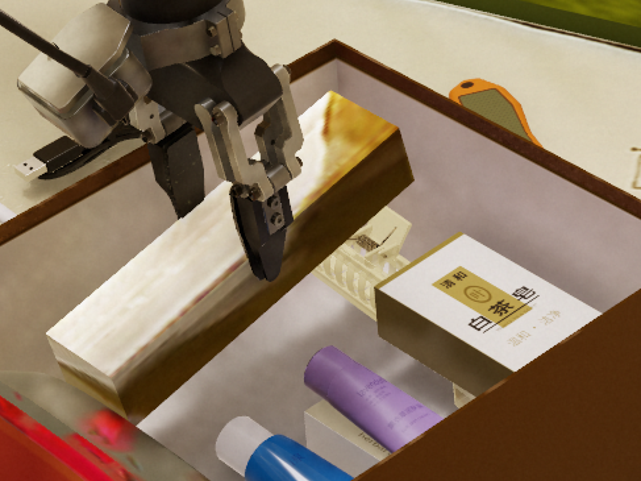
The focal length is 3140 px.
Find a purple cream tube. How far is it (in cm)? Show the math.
Position in the image: (348, 381)
Edge pixels: (354, 422), (383, 378)
Size in pixels = sqrt((383 - 354)^2 + (422 - 378)^2) = 53 px
Actual size ≈ 2.5 cm
Depth = focal length * actual size / size in pixels = 3140 * 2.5 / 53 = 148.1 cm
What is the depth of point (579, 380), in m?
1.325
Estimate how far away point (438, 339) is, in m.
1.425
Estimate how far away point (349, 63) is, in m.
1.511
